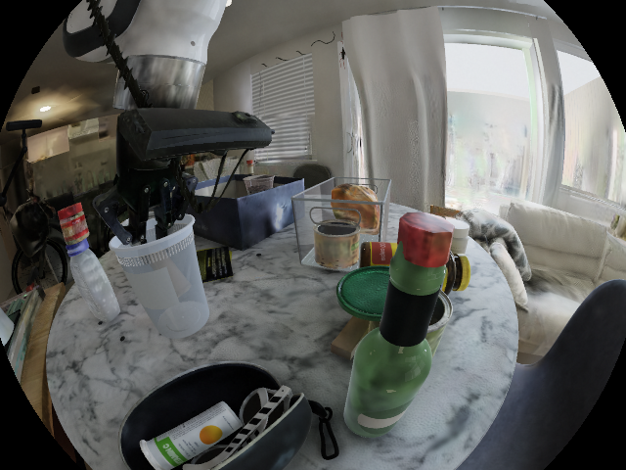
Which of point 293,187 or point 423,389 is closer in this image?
point 423,389

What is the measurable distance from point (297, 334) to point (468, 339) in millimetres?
212

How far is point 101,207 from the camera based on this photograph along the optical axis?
0.141m

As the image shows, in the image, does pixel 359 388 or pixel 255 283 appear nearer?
pixel 359 388

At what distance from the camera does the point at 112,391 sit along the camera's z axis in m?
0.140

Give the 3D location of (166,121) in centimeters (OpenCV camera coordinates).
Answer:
(-9.1, -7.0, 10.8)

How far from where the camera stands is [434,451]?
0.338 feet

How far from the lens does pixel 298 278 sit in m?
0.372

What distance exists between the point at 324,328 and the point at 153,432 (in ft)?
0.735

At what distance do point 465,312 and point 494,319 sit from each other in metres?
0.048

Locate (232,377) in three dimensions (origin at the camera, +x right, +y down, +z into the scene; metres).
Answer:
(-0.075, 0.132, 0.172)

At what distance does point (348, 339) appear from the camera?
22.5 centimetres

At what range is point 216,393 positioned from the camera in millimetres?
161

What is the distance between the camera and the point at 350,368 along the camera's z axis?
8.01 inches

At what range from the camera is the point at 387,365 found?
0.099 metres

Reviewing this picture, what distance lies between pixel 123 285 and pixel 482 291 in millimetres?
664

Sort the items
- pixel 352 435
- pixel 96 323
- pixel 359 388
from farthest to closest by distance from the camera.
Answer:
1. pixel 96 323
2. pixel 352 435
3. pixel 359 388
